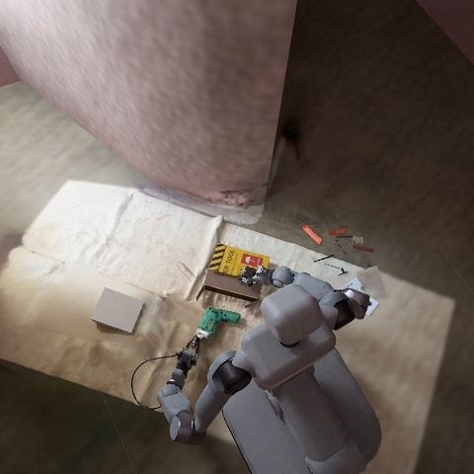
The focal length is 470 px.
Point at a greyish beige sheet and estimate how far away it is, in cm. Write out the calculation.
Position in the image: (370, 282)
Endpoints: (366, 268), (376, 299)
Size in pixels = √((376 − 366)² + (299 − 268)²) = 33 px
True size ≈ 17.4 cm
Distance = focal length × true size / size in pixels = 470 × 17.4 / 33 = 247.8 cm
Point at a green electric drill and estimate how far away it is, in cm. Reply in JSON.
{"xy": [208, 331], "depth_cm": 226.4}
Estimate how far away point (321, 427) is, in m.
1.769
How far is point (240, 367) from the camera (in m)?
1.511
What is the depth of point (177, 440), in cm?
165.6
